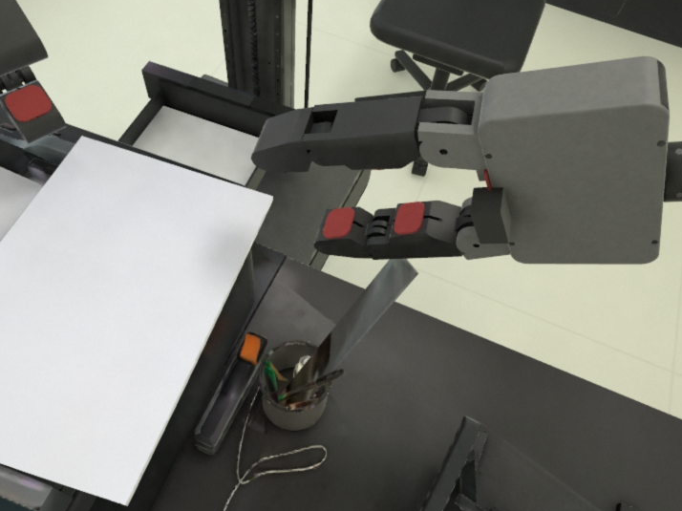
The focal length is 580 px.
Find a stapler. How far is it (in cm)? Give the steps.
Pixel: (210, 433)
Edges: (201, 450), (261, 335)
Span in the image = √((261 − 201)² + (450 − 335)²) = 130 px
True span ≈ 16.0 cm
Depth = focal length × true span / span in the image = 580 × 16.0 / 130 = 71.4 cm
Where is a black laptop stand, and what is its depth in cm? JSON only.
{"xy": [453, 474], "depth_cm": 67.7}
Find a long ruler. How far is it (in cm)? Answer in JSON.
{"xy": [325, 354], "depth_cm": 71.1}
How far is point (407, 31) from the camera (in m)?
1.644
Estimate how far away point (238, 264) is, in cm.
54.2
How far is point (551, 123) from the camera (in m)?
0.366
